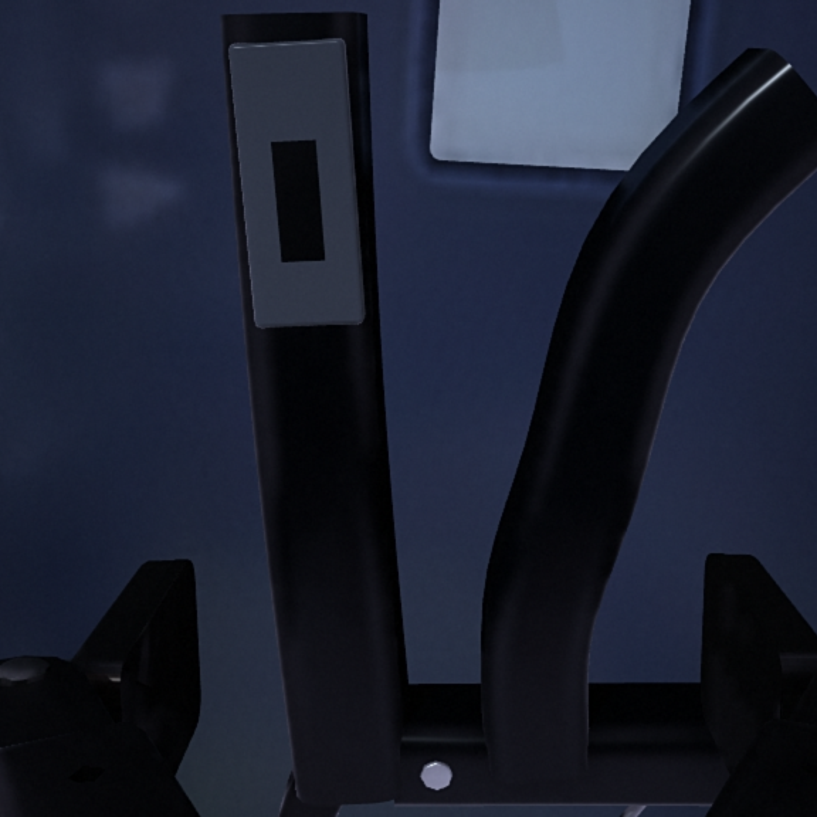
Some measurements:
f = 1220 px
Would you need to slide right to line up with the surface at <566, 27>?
yep

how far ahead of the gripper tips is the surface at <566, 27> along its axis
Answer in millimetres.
9 millimetres

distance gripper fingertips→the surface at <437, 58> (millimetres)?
73 millimetres

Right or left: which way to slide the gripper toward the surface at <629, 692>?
right

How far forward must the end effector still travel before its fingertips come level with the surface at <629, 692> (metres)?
0.009 metres

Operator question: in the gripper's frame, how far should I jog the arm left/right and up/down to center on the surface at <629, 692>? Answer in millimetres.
right by 26 millimetres / down by 15 millimetres

